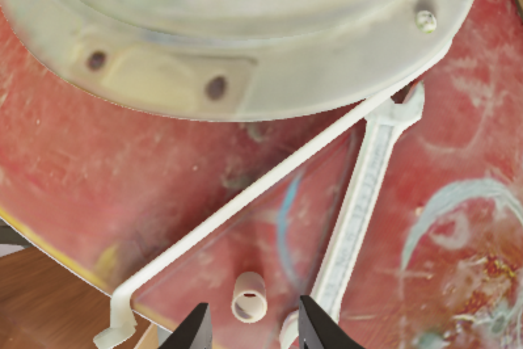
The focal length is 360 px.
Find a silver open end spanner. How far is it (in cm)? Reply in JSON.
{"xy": [382, 129], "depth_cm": 14.8}
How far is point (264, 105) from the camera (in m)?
0.102
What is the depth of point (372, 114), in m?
0.146
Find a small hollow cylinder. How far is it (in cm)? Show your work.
Position in the image: (243, 307)
Edge pixels: (233, 297), (266, 297)
Size in pixels = 266 - 233 = 33 px
True size ≈ 1.2 cm
Distance from the camera = focal length * true size / size in pixels = 360 * 1.2 / 33 = 13.1 cm
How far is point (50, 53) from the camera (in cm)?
9.4
